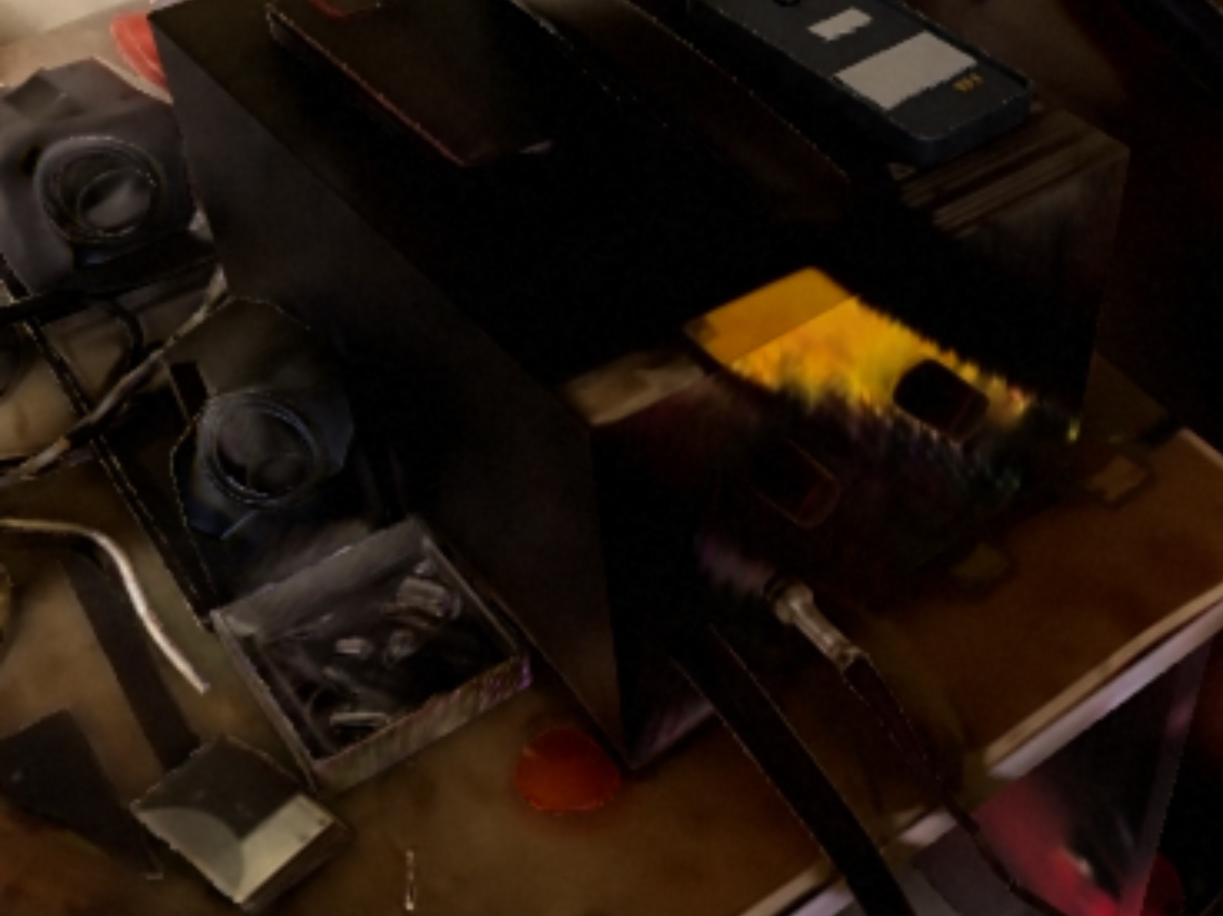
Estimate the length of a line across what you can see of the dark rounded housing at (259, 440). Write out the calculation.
Actual size ≈ 5.8 cm
Edges: (173, 469), (356, 408)
Apparent size = √((356 − 173)² + (469 − 408)²) = 193 px
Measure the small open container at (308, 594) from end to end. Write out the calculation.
Actual size ≈ 7.3 cm
Edges: (263, 710), (476, 586)
Apparent size = √((476 − 263)² + (710 − 586)²) = 246 px
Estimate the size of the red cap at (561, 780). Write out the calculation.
Actual size ≈ 2.6 cm
Edges: (541, 809), (592, 740)
Apparent size = √((592 − 541)² + (809 − 740)²) = 86 px
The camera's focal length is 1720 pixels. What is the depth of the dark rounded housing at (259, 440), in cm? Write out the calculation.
Distance = focal length × actual size ÷ apparent size = 1720 × 5.8 ÷ 193 = 51.7 cm
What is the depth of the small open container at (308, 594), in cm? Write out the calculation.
Distance = focal length × actual size ÷ apparent size = 1720 × 7.3 ÷ 246 = 51.0 cm
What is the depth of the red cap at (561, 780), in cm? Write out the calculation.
Distance = focal length × actual size ÷ apparent size = 1720 × 2.6 ÷ 86 = 52.0 cm
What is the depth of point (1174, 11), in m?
0.591
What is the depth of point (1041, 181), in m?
0.509
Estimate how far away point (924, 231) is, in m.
0.489
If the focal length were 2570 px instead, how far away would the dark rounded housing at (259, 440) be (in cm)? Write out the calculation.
Distance = focal length × actual size ÷ apparent size = 2570 × 5.8 ÷ 193 = 77.2 cm
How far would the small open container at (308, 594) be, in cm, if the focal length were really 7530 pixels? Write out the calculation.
Distance = focal length × actual size ÷ apparent size = 7530 × 7.3 ÷ 246 = 223.5 cm
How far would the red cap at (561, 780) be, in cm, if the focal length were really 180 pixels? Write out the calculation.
Distance = focal length × actual size ÷ apparent size = 180 × 2.6 ÷ 86 = 5.4 cm
